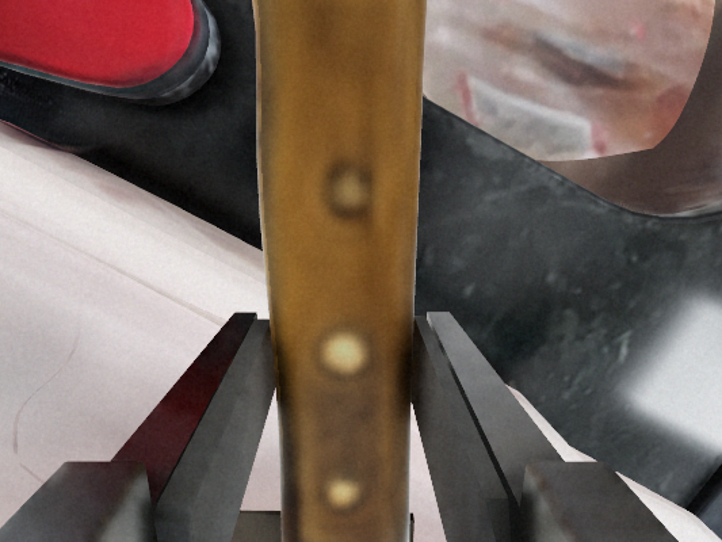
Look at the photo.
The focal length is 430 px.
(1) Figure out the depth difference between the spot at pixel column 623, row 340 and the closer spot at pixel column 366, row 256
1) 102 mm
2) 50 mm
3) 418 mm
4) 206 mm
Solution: 4
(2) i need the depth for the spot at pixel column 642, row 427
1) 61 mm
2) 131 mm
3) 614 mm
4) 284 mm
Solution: 4
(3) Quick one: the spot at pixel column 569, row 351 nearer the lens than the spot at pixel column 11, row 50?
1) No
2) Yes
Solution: 1
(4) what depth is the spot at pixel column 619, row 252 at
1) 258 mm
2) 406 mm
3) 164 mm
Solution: 1
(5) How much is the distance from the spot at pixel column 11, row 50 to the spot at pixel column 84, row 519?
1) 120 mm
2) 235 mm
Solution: 2
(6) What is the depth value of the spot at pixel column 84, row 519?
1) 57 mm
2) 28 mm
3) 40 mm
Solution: 2
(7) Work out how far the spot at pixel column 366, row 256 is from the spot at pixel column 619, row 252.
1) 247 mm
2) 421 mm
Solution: 1
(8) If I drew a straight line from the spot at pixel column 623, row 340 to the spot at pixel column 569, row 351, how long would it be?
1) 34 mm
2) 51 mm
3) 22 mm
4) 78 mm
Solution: 1
